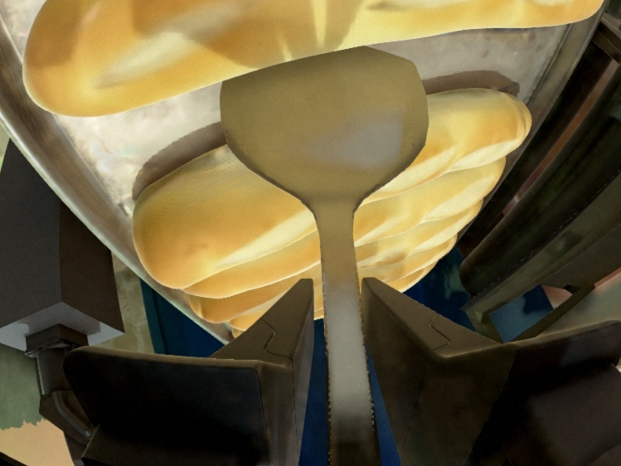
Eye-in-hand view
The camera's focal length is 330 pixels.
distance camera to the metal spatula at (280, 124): 13.7 cm.
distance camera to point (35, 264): 27.4 cm.
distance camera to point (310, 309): 8.3 cm.
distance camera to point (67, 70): 7.5 cm.
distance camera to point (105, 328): 34.3 cm.
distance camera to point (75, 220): 34.6 cm.
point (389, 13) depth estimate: 10.8 cm.
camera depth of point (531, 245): 36.8 cm.
